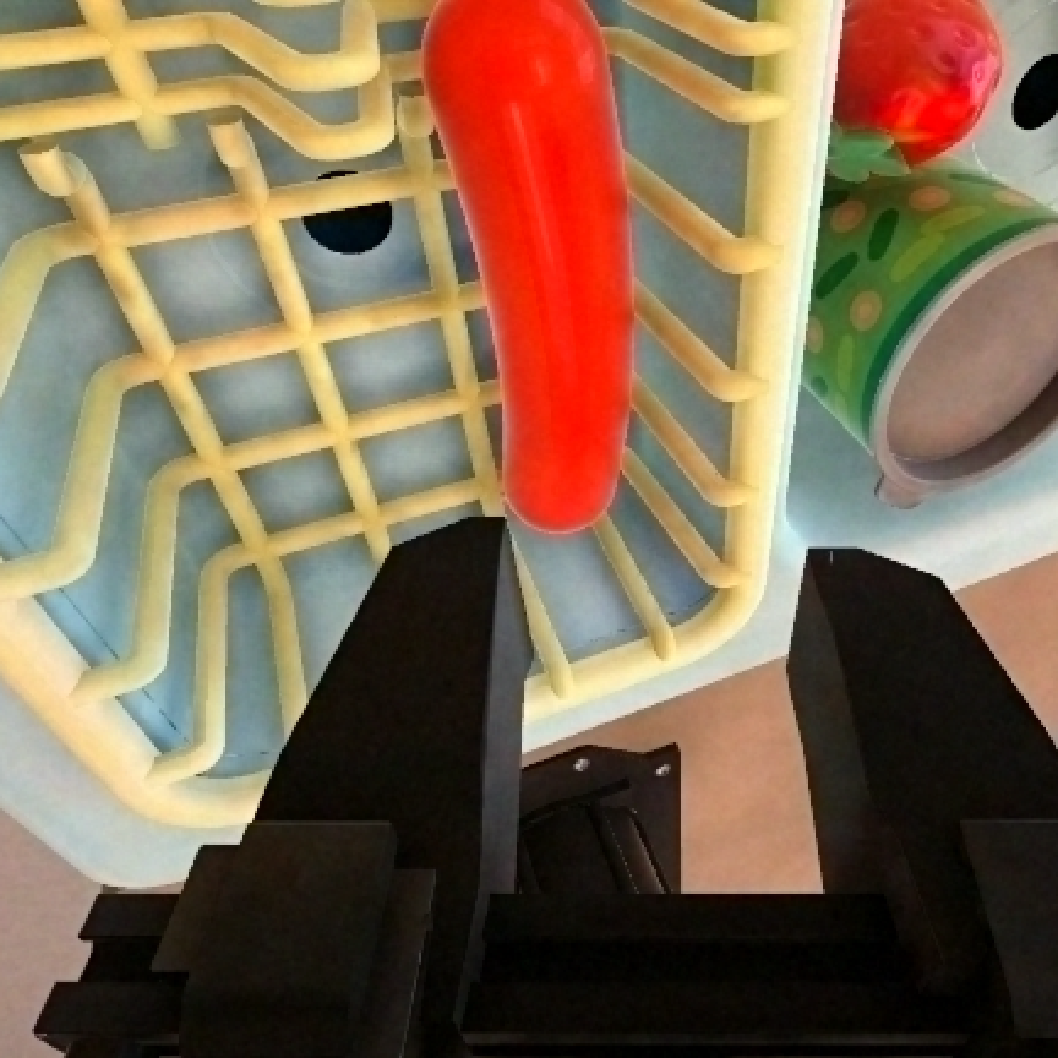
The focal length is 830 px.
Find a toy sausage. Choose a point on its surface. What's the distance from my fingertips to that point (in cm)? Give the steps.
Where the fingertips would meet: at (660, 593), depth ~ 10.1 cm
Toy sausage: at (571, 219), depth ~ 12.5 cm
Ahead = object depth - fingertip depth = 12.5 - 10.1 = 2.4 cm
Right of the fingertips ~ -1.3 cm
Down from the fingertips ~ -5.5 cm
Straight-line distance = sqrt(ahead**2 + right**2 + down**2) = sqrt(2.4**2 + (-1.3)**2 + (-5.5)**2) = 6.1 cm
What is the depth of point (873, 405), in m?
0.170
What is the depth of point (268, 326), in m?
0.156
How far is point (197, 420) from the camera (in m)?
0.160
